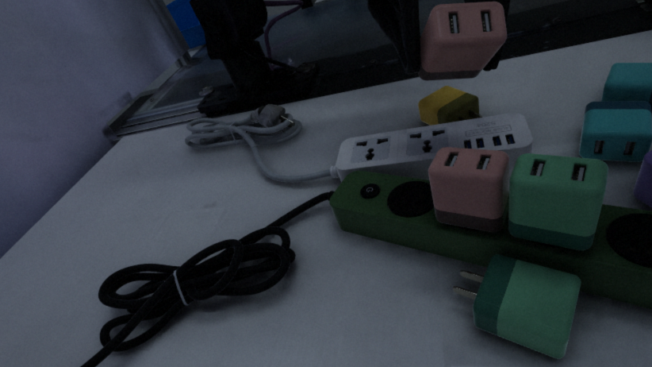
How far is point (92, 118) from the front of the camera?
0.621 m

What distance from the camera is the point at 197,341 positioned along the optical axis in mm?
266

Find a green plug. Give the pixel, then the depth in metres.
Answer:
(543,186), 0.177 metres

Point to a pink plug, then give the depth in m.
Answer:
(442, 49), 0.205 m

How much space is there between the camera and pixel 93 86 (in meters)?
0.629

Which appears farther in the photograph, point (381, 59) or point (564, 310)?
point (381, 59)

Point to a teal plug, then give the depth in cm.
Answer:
(626, 78), 29.8 cm

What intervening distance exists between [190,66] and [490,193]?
81.3cm

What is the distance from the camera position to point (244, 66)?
1.725ft

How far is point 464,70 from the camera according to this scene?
23.0 cm

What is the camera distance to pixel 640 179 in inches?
9.17

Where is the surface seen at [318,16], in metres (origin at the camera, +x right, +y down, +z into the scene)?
(-0.016, -0.378, 0.830)

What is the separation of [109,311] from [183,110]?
418 mm

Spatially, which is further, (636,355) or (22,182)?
(22,182)

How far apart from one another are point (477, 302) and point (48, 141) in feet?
2.054

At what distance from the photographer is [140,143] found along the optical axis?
591mm

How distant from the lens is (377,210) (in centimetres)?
26.8

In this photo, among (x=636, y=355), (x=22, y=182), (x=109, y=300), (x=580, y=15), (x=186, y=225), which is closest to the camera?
(x=636, y=355)

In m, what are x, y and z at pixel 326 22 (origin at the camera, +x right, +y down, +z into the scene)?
(0.002, -0.340, 0.775)

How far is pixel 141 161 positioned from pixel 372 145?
1.228ft
